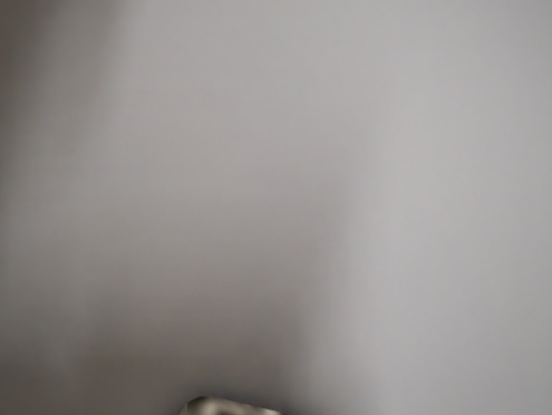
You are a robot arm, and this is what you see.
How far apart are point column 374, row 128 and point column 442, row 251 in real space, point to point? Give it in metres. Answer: 0.016 meters
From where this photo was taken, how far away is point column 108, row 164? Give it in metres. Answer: 0.105 meters
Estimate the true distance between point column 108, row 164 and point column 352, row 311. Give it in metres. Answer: 0.032 meters
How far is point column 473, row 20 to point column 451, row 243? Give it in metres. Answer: 0.024 meters
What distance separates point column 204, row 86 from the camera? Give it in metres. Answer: 0.102 meters
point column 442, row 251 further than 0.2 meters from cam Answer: no
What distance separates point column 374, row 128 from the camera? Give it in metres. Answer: 0.105 meters
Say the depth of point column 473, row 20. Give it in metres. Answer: 0.101 meters
